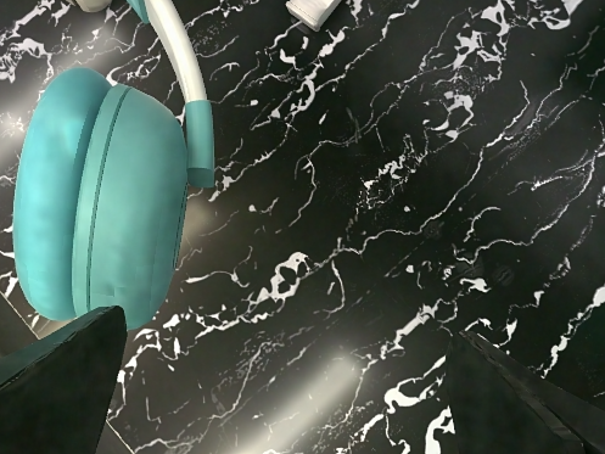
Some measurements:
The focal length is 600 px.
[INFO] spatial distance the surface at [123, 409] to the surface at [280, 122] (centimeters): 27
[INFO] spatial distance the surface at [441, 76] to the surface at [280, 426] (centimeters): 32
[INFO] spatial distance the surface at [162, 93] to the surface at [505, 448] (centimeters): 46
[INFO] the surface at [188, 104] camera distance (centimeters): 20
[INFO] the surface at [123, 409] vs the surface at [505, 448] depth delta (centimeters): 36
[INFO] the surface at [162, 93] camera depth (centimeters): 51
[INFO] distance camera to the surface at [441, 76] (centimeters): 51
